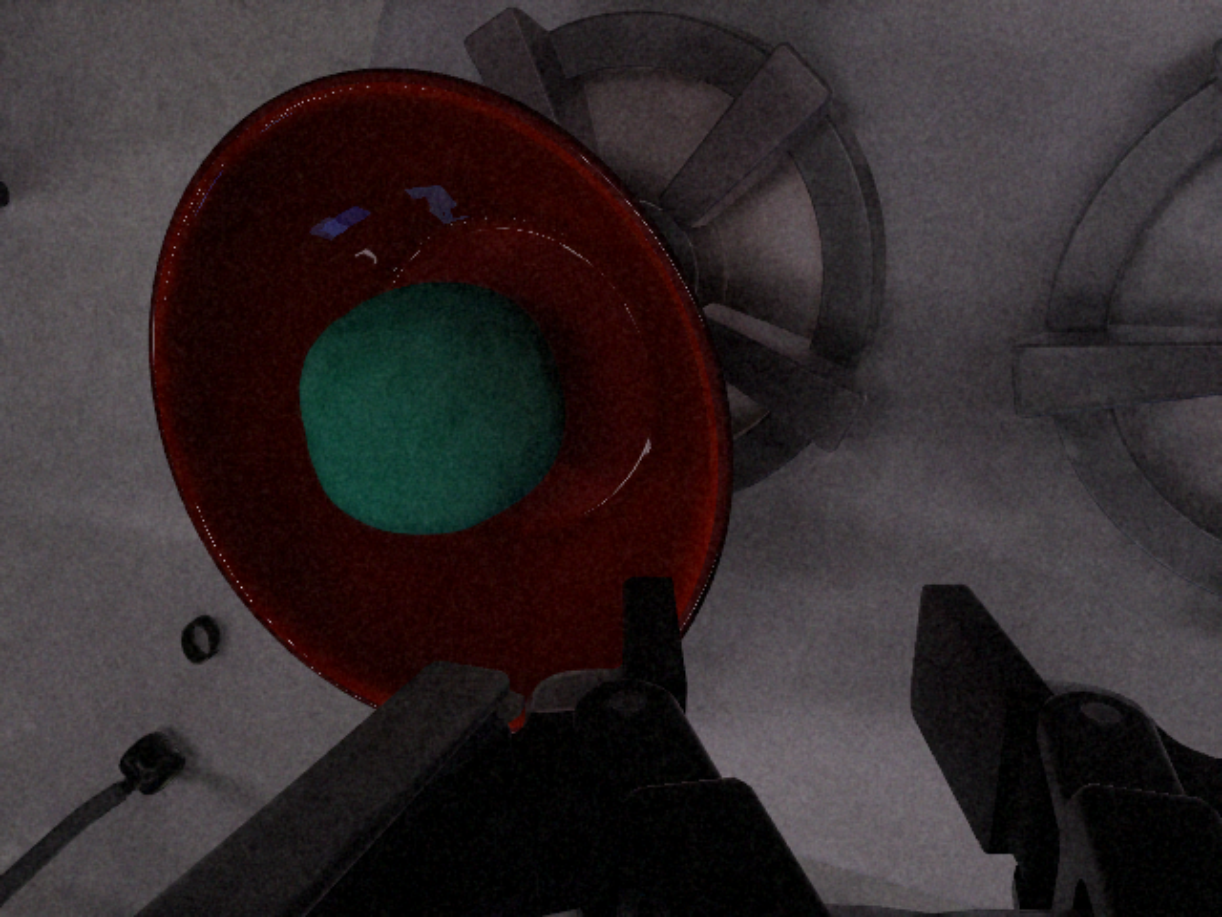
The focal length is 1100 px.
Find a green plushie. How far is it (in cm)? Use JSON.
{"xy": [388, 426], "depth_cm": 24.9}
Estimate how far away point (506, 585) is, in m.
0.30
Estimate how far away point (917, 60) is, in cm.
26.0
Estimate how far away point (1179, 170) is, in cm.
23.4
